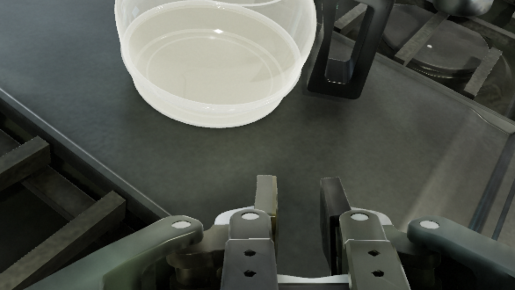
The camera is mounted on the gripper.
Please identify which of the stove grate near (4, 165) and the glass pot near (251, 36) is closest to the gripper fingertips. Use a full sentence. Between the stove grate near (4, 165) and the glass pot near (251, 36), the end effector is closest to the glass pot.
Align with the surface at (56, 225): left or right? Use a full sentence. From the hand's current position, the surface at (56, 225) is to the left.
Is the gripper going to be short of the surface at (56, 225) even after moving 23 cm in the direction it points? No.
